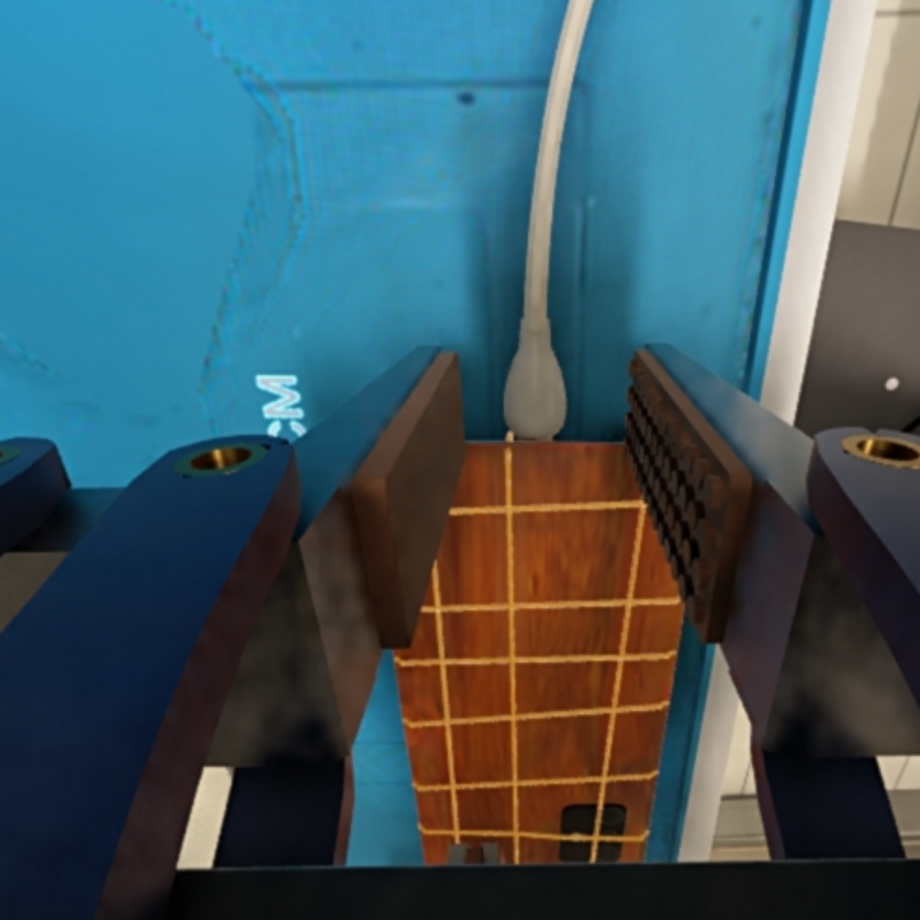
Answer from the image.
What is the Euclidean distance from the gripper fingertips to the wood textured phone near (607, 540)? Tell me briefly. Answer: From the fingertips, the distance to the wood textured phone near (607, 540) comes to 4cm.
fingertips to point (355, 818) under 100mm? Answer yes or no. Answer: no
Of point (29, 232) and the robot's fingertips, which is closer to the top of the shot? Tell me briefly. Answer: Point (29, 232) is closer to the top edge than the robot's fingertips.
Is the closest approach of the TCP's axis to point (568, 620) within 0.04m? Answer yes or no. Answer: no
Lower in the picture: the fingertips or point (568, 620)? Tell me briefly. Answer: In the picture, point (568, 620) appears lower than the fingertips.
